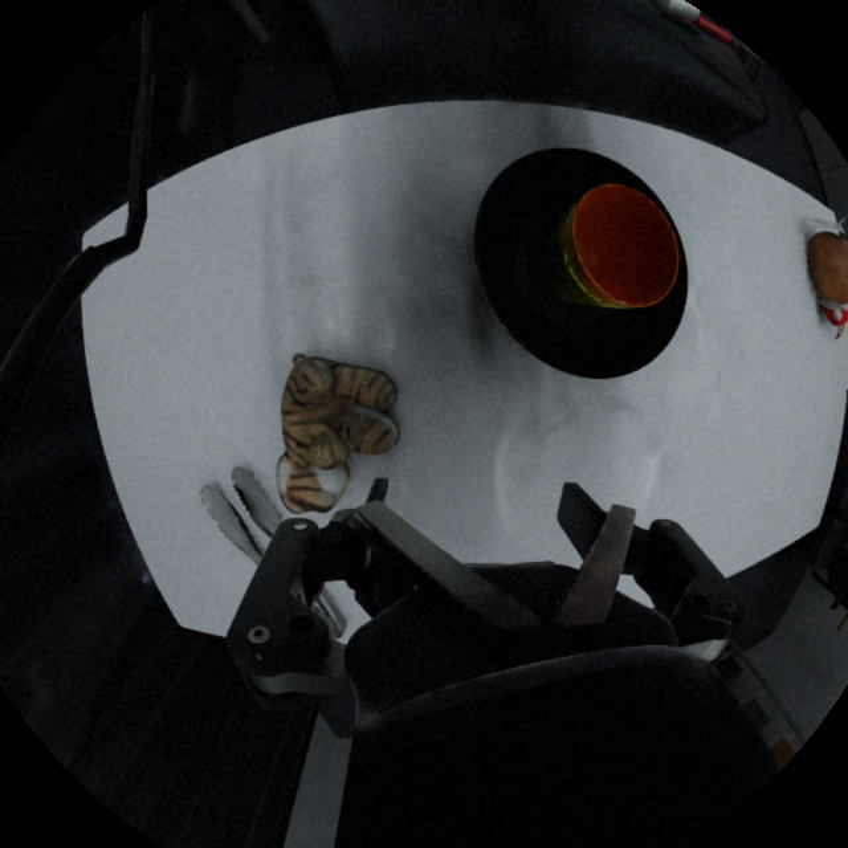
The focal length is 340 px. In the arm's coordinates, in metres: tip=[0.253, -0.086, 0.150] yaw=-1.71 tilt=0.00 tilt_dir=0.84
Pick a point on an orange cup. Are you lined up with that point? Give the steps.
Orange cup: pixel (627, 253)
Where the gripper would land: (456, 422)
Error right in the image ≈ 0.116 m
Error up in the image ≈ 0.148 m
Image right, in the arm's axes = (cos(yaw), sin(yaw)) = (cos(-1.71), sin(-1.71)) = (-0.139, -0.990)
Image up, in the arm's axes = (-sin(yaw), cos(yaw)) = (0.990, -0.139)
Move = error right · image right + error up · image up = 0.116 · (-0.139, -0.990) + 0.148 · (0.990, -0.139) = (0.130, -0.135) m
Goal = tip + move = (0.253, -0.086) + (0.130, -0.135) = (0.383, -0.221) m
Distance to move = √(0.130² + (-0.135)²) = 0.187 m
Lined up (within 0.02 m)? 0.187 ≥ 0.02, so no
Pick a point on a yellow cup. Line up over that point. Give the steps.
Yellow cup: pixel (553, 264)
Where the gripper would land: (456, 422)
Error right in the image ≈ 0.054 m
Error up in the image ≈ 0.128 m
Image right, in the arm's axes = (cos(yaw), sin(yaw)) = (cos(-1.71), sin(-1.71)) = (-0.139, -0.990)
Image up, in the arm's axes = (-sin(yaw), cos(yaw)) = (0.990, -0.139)
Move = error right · image right + error up · image up = 0.054 · (-0.139, -0.990) + 0.128 · (0.990, -0.139) = (0.119, -0.071) m
Goal = tip + move = (0.253, -0.086) + (0.119, -0.071) = (0.372, -0.157) m
Distance to move = √(0.119² + (-0.071)²) = 0.139 m
Lined up before the move (within 0.02 m)? 0.139 ≥ 0.02, so no
